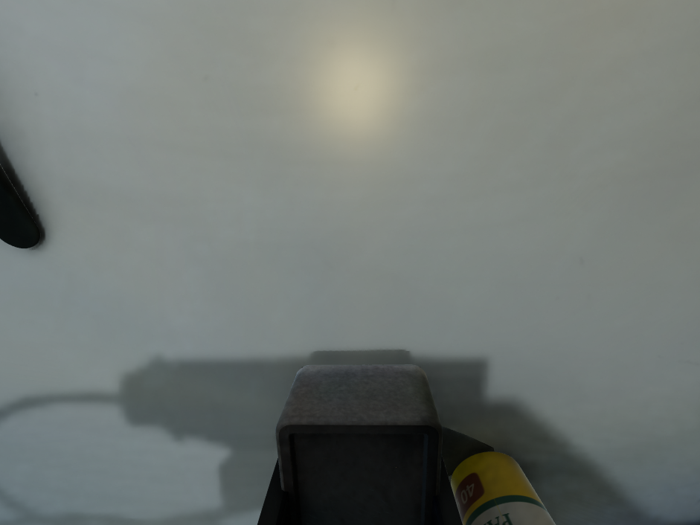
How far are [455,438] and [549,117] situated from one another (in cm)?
15.9

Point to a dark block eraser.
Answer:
[353,417]

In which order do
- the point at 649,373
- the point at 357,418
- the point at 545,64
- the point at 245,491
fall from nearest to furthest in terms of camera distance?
the point at 357,418 → the point at 545,64 → the point at 649,373 → the point at 245,491

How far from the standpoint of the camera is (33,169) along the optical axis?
0.13 metres

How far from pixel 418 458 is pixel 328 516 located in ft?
0.12

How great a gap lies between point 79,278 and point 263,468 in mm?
131

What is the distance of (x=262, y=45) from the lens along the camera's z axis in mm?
115

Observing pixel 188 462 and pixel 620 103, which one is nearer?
pixel 620 103

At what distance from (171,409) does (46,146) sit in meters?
0.13

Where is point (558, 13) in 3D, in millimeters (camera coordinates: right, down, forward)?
(79, -94, 109)

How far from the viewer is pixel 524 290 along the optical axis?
0.14 meters

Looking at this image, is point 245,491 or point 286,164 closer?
point 286,164

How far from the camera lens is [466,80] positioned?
0.12m

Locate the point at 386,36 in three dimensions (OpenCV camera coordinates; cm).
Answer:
(1.4, -8.6, 11.3)

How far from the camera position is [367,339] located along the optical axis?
14.4 centimetres

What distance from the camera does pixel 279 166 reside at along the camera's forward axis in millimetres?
126

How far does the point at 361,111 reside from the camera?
120mm

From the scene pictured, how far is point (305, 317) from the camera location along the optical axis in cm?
14.2
